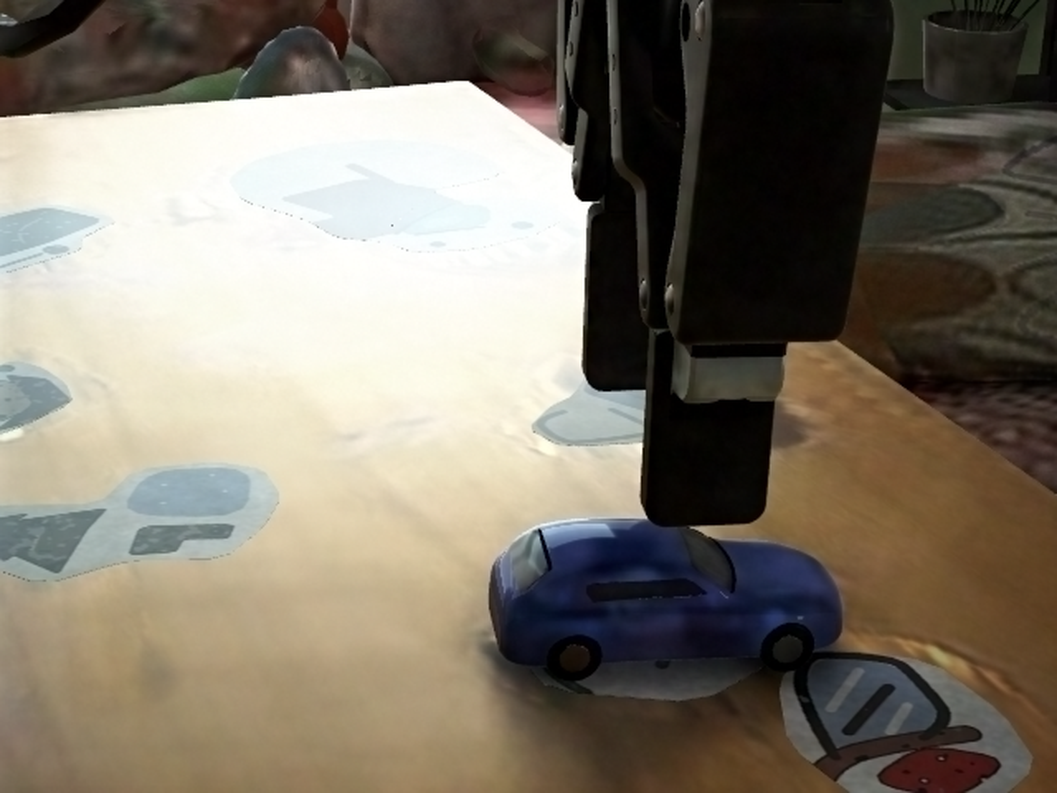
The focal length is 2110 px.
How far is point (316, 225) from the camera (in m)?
0.644
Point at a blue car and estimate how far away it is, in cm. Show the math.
Pixel: (740, 593)
Edge pixels: (488, 604), (838, 588)
Span in the image = √((838 − 488)² + (604 − 588)²) = 350 px
Physical span ≈ 6.9 cm
Depth = focal length × physical span / span in the image = 2110 × 6.9 / 350 = 41.6 cm
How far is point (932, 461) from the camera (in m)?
0.500
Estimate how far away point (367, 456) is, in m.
0.493
